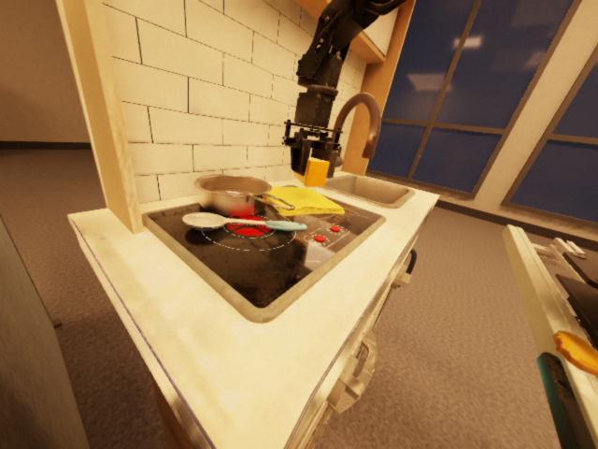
Need depth of the cheese wedge located at 318,168 from the camera. Use millimeters. Just the number.
297
I'd like to know the distance between the silver pot located at 214,198 and the cheese wedge located at 318,168. Use millimeters. Just the number.
145
I'd like the distance from the camera to the silver pot located at 214,198. Use millimeters. Just the number.
236
